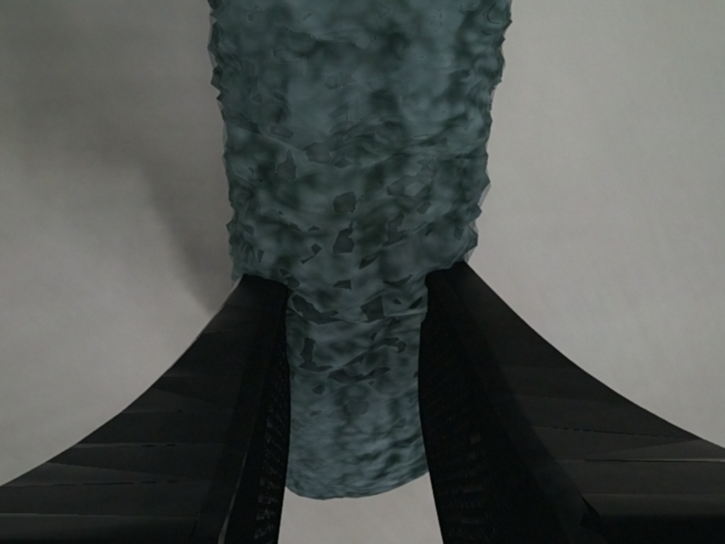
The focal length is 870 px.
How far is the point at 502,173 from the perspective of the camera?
191 mm

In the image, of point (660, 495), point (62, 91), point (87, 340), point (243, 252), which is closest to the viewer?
point (660, 495)

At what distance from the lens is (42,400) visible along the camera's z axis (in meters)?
0.192

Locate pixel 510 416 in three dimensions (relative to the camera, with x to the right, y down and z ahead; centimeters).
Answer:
(1.3, 1.3, 7.8)

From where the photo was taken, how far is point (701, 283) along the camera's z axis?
8.69 inches

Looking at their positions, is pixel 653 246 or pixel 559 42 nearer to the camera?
pixel 559 42

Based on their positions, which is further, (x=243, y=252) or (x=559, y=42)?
(x=559, y=42)

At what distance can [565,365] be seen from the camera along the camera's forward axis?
90 mm

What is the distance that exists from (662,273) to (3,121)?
0.154 meters

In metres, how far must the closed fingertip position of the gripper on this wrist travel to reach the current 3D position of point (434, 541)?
0.139

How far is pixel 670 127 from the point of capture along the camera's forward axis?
0.640ft

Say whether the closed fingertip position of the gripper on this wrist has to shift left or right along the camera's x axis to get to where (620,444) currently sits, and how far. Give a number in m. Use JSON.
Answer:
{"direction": "right", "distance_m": 0.023}

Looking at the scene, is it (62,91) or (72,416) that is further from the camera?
(72,416)

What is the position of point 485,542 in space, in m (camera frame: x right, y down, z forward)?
(0.012, 0.027, 0.087)

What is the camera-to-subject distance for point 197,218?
17.9 centimetres

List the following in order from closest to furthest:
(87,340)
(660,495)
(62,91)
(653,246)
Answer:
(660,495) < (62,91) < (87,340) < (653,246)

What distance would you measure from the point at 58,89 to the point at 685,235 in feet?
0.481

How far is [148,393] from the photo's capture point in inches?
3.45

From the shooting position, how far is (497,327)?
0.323 feet

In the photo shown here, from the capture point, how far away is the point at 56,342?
186 millimetres

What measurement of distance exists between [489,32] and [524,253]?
0.376 ft

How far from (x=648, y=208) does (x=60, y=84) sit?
0.435 feet

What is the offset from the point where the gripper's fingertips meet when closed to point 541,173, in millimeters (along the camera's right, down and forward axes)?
(41, -29, 66)

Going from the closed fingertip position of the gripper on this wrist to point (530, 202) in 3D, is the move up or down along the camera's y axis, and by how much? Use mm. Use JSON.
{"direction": "up", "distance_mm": 23}

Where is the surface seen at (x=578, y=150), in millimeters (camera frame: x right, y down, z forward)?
(48, -27, 192)

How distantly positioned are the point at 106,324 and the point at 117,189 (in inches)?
1.25

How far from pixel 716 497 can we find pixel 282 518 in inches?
7.10
